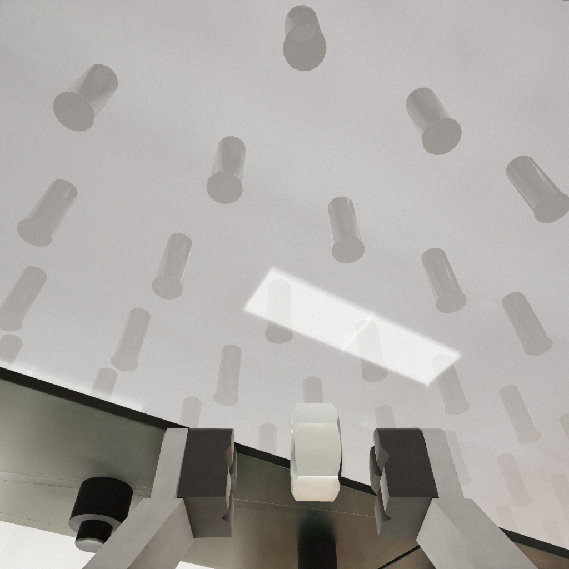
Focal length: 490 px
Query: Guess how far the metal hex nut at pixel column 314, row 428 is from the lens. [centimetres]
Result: 10.7
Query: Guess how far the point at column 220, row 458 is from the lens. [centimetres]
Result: 10.1
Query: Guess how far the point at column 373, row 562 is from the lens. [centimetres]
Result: 17.0
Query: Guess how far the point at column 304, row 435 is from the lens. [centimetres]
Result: 10.6
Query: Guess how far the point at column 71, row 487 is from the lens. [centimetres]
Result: 13.8
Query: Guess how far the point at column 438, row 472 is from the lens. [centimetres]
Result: 9.9
